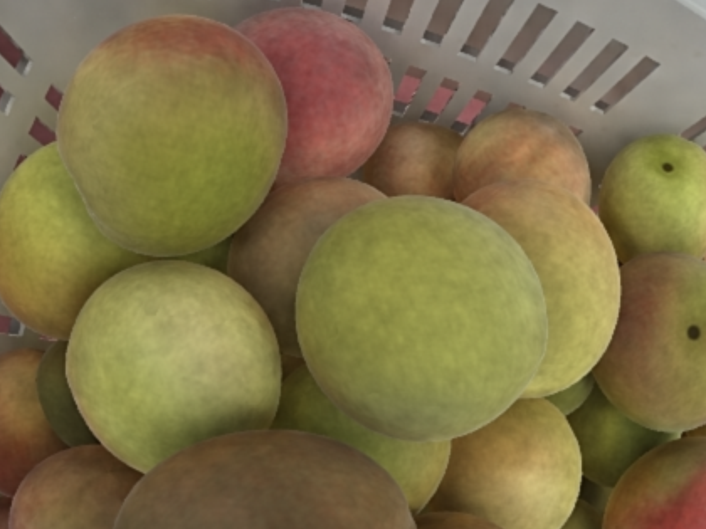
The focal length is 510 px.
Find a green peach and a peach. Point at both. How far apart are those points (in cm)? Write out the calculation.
Green peach: at (464, 324), depth ≈ 8.6 cm
Peach: at (185, 91), depth ≈ 8.9 cm
Gap across the image ≈ 6.7 cm
Depth gap = 8.9 − 8.6 = 0.3 cm
Distance = √(gap across the image² + depth gap²) = √(6.7² + 0.3²) = 6.7 cm
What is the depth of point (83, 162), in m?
0.093
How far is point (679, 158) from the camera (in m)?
0.142
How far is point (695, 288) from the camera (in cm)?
12.1
